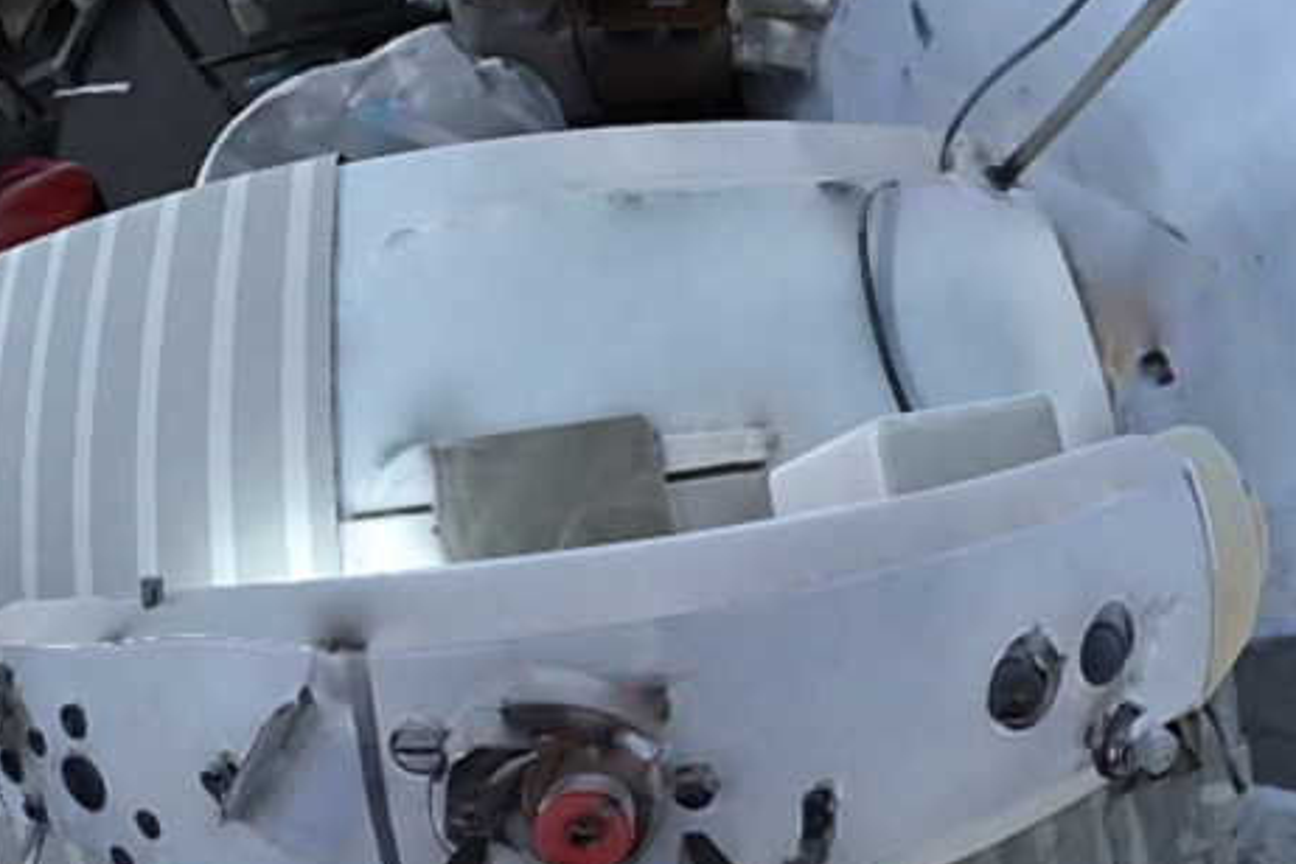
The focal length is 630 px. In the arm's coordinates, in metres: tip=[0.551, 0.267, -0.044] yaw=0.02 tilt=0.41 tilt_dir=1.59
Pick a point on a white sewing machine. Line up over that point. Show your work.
White sewing machine: pixel (882, 674)
Spot straight below the gripper: (583, 820)
Gap right in the picture ≈ 0.073 m
Gap up in the picture ≈ 0.028 m
Picture right, in the arm's axes = (cos(yaw), sin(yaw)) = (cos(0.02), sin(0.02)) = (1.000, 0.020)
Picture up, in the arm's axes = (-sin(yaw), cos(yaw)) = (-0.020, 1.000)
Move = gap right × picture right + gap up × picture up = 0.073 × (1.000, 0.020) + 0.028 × (-0.020, 1.000) = (0.072, 0.029) m
Target = tip + move = (0.551, 0.267) + (0.072, 0.029) = (0.623, 0.296) m
Distance to move = √(0.072² + 0.029²) = 0.078 m
Lined up before the move (within 0.02 m)? 0.078 ≥ 0.02, so no
